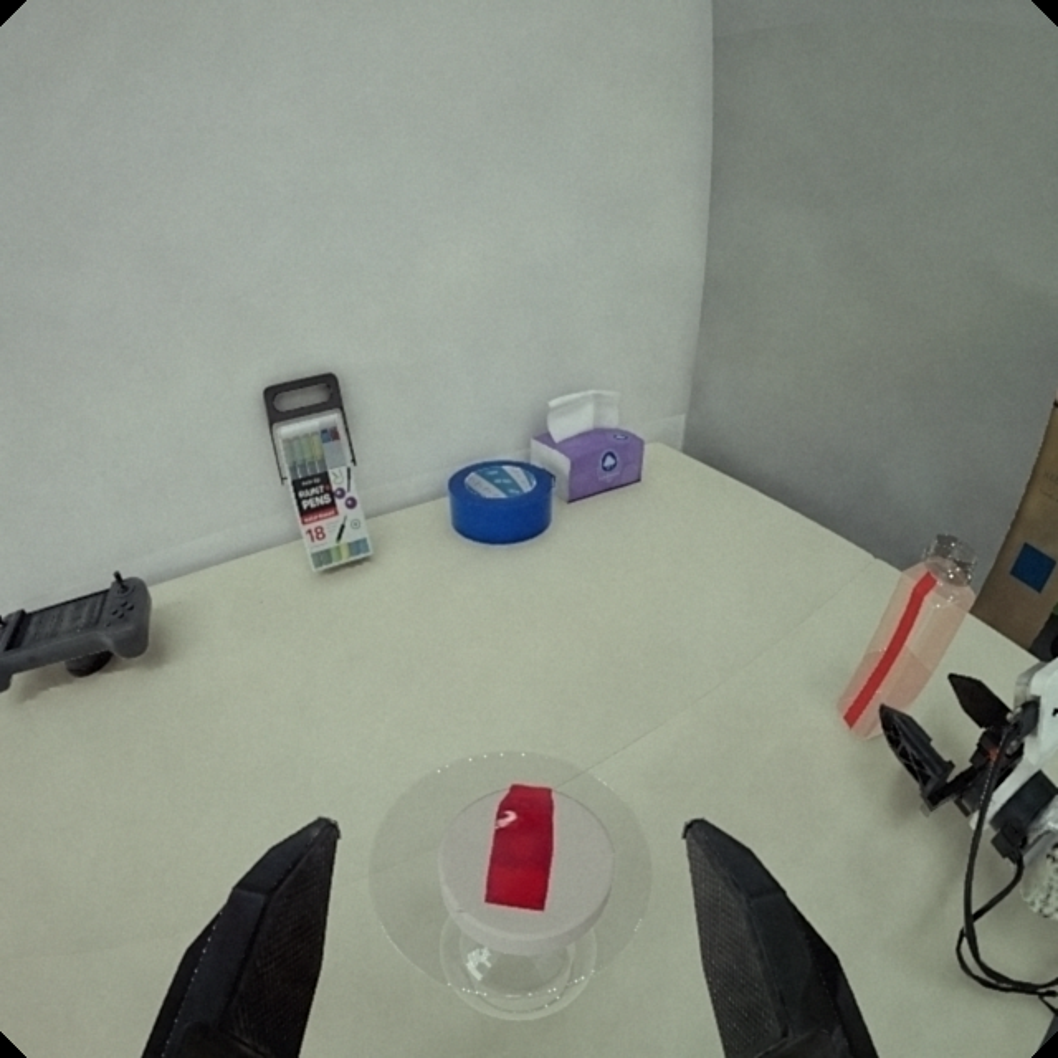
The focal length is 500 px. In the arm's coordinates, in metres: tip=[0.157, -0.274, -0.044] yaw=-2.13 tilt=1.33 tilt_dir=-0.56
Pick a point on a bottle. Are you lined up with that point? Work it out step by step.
Bottle: pixel (943, 569)
Going straight down, the gripper lands at: (522, 853)
Error right in the image ≈ 0.258 m
Error up in the image ≈ 0.149 m
Image right, in the arm's axes = (cos(yaw), sin(yaw)) = (cos(-2.13), sin(-2.13)) = (-0.531, -0.848)
Image up, in the arm's axes = (-sin(yaw), cos(yaw)) = (0.848, -0.531)
Move = error right × image right + error up × image up = 0.258 × (-0.531, -0.848) + 0.149 × (0.848, -0.531) = (-0.011, -0.298) m
Target = tip + move = (0.157, -0.274) + (-0.011, -0.298) = (0.146, -0.572) m
Length of the move = √((-0.011)² + (-0.298)²) = 0.298 m
Lined up (within 0.02 m)? 0.298 ≥ 0.02, so no
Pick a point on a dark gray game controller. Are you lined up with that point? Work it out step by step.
Dark gray game controller: pixel (101, 625)
Going straight down, the gripper lands at: (522, 853)
Error right in the image ≈ -0.364 m
Error up in the image ≈ 0.183 m
Image right, in the arm's axes = (cos(yaw), sin(yaw)) = (cos(-2.13), sin(-2.13)) = (-0.531, -0.848)
Image up, in the arm's axes = (-sin(yaw), cos(yaw)) = (0.848, -0.531)
Move = error right × image right + error up × image up = -0.364 × (-0.531, -0.848) + 0.183 × (0.848, -0.531) = (0.348, 0.211) m
Target = tip + move = (0.157, -0.274) + (0.348, 0.211) = (0.505, -0.063) m
Length of the move = √(0.348² + 0.211²) = 0.407 m
Lined up (within 0.02 m)? 0.407 ≥ 0.02, so no
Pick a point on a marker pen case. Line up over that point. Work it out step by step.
Marker pen case: pixel (326, 503)
Going straight down, the gripper lands at: (522, 853)
Error right in the image ≈ -0.201 m
Error up in the image ≈ 0.374 m
Image right, in the arm's axes = (cos(yaw), sin(yaw)) = (cos(-2.13), sin(-2.13)) = (-0.531, -0.848)
Image up, in the arm's axes = (-sin(yaw), cos(yaw)) = (0.848, -0.531)
Move = error right × image right + error up × image up = -0.201 × (-0.531, -0.848) + 0.374 × (0.848, -0.531) = (0.424, -0.028) m
Target = tip + move = (0.157, -0.274) + (0.424, -0.028) = (0.581, -0.302) m
Length of the move = √(0.424² + (-0.028)²) = 0.425 m
Lined up before moving (within 0.02 m)? 0.425 ≥ 0.02, so no
